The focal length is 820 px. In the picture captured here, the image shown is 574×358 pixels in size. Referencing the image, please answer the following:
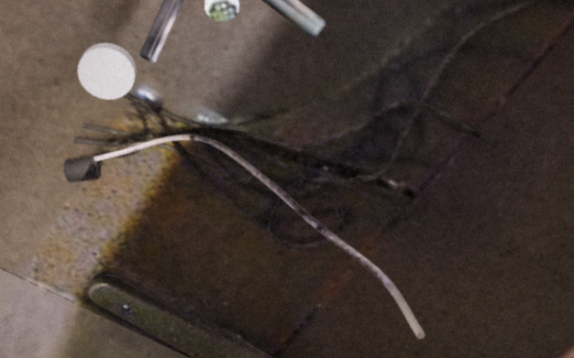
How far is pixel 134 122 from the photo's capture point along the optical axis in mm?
1192

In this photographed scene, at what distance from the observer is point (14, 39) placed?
1120 mm

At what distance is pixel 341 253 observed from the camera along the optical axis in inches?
52.27

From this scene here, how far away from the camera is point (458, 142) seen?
4.004ft

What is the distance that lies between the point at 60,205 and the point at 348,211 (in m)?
0.451

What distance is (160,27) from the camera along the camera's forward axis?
2.295ft

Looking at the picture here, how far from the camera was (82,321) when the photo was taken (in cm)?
134.8

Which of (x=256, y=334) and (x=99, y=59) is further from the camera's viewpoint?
(x=256, y=334)

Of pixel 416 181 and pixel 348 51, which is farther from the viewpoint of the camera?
pixel 416 181

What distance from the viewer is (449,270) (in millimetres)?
1351

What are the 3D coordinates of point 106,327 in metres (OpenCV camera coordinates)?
(-0.305, 0.251, 1.371)

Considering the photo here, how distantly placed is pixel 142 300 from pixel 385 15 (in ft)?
1.985

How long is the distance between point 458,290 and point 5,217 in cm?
74.8

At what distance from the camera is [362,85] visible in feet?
3.830

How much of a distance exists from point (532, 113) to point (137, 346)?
29.28 inches

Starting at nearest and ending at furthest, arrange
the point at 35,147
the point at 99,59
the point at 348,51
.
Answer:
1. the point at 99,59
2. the point at 348,51
3. the point at 35,147

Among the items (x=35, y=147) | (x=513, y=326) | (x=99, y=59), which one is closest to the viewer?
(x=99, y=59)

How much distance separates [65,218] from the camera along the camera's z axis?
1281mm

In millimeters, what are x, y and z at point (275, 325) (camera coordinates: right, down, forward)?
(-20, 254, 1409)

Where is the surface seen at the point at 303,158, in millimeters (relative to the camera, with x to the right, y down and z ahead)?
(24, -30, 1231)

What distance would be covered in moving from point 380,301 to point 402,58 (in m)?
0.447

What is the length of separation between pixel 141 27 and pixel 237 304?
0.513m

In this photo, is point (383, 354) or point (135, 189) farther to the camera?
point (383, 354)
